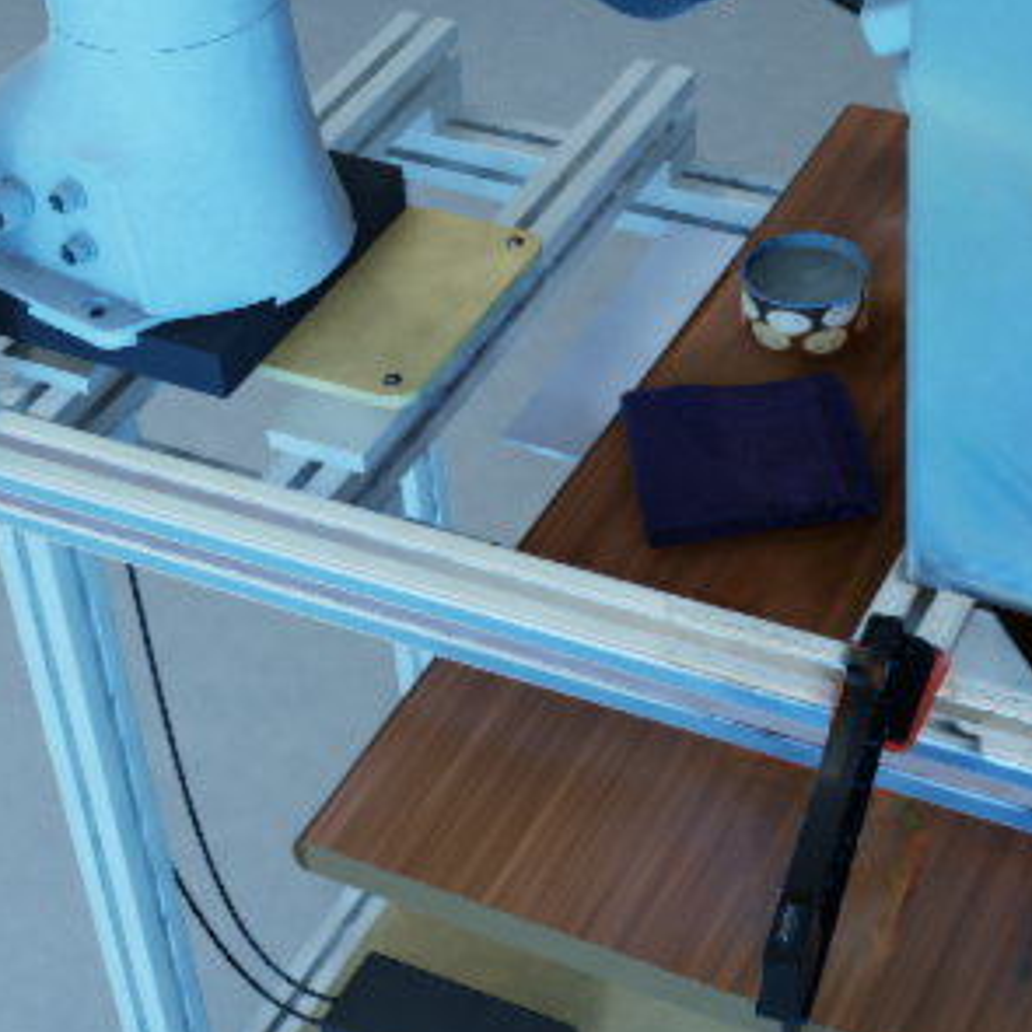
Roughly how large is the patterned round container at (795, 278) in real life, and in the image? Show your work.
True span ≈ 6.2 cm
Edge pixels: (742, 293), (867, 293)
Span in the image = 867 - 742 = 125 px
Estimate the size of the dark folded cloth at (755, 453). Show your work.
True span ≈ 11.2 cm
Edge pixels: (633, 471), (863, 439)
Span in the image = √((863 - 633)² + (471 - 439)²) = 232 px
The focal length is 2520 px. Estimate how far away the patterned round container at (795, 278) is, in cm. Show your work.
Distance from the camera = focal length × true span / span in the image = 2520 × 6.2 / 125 = 125.0 cm
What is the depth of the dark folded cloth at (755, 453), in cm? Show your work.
Distance from the camera = focal length × true span / span in the image = 2520 × 11.2 / 232 = 121.7 cm
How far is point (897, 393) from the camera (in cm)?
124.1
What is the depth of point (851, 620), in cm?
111.3
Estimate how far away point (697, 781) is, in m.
1.04
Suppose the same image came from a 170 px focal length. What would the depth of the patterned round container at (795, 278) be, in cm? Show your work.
Distance from the camera = focal length × true span / span in the image = 170 × 6.2 / 125 = 8.4 cm
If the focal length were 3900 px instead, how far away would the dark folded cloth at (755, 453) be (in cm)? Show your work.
Distance from the camera = focal length × true span / span in the image = 3900 × 11.2 / 232 = 188.3 cm
